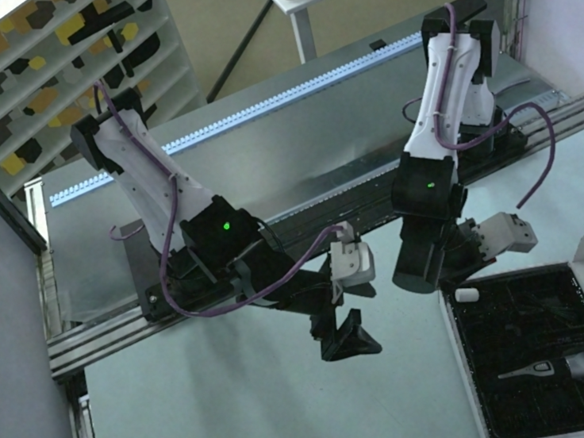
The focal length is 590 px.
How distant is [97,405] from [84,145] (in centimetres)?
48.6

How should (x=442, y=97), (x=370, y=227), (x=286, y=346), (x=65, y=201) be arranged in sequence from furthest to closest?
(x=65, y=201) → (x=370, y=227) → (x=286, y=346) → (x=442, y=97)

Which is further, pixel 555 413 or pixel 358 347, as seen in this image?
pixel 555 413

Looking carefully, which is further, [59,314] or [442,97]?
[59,314]

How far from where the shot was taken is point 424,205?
27.95 inches

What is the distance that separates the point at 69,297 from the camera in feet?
3.881

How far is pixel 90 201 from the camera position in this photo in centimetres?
137.0

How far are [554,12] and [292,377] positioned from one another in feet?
3.116

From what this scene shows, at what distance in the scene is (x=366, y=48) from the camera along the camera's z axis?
5.052 ft

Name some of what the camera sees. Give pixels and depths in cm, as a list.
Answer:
- comb attachment (553, 400): 82.0 cm

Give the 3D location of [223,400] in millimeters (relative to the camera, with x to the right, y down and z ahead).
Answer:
(-115, 303, 978)

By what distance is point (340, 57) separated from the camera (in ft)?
5.042

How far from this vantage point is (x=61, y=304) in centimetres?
117.6

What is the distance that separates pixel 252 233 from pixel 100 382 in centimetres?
51.2

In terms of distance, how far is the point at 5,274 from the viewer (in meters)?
1.090

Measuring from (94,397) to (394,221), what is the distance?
64.1cm

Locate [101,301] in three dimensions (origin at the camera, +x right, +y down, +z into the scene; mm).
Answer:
(-375, 162, 1159)

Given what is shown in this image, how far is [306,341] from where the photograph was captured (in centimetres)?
101.7
